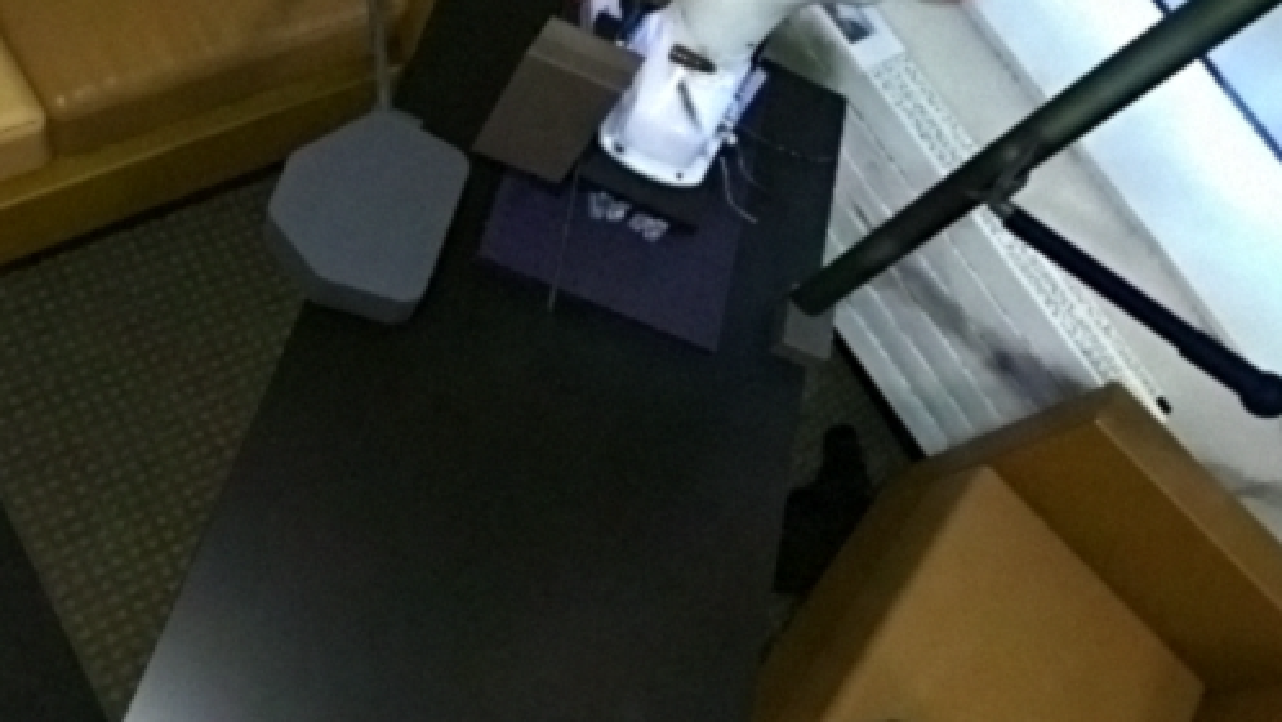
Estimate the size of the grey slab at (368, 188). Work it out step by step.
Physical size: about 22.2 cm
Edge pixels: (325, 306), (395, 116)
Apparent size = sqrt((395 - 325)^2 + (306 - 116)^2) = 202 px
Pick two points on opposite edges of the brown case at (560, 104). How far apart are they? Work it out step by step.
Physical size: about 10.3 cm
Edge pixels: (513, 76), (598, 127)
Apparent size = sqrt((598 - 513)^2 + (127 - 76)^2) = 99 px
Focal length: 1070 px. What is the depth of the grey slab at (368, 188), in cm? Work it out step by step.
Depth = focal length * physical size / apparent size = 1070 * 22.2 / 202 = 117.6 cm
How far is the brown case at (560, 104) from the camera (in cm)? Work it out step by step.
Depth = focal length * physical size / apparent size = 1070 * 10.3 / 99 = 111.3 cm
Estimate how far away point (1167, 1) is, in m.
1.853
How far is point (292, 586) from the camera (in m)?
1.033
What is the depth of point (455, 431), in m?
1.156
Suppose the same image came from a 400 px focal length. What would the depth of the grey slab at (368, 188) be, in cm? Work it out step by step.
Depth = focal length * physical size / apparent size = 400 * 22.2 / 202 = 44.0 cm
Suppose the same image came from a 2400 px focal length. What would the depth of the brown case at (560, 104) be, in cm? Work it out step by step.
Depth = focal length * physical size / apparent size = 2400 * 10.3 / 99 = 249.7 cm
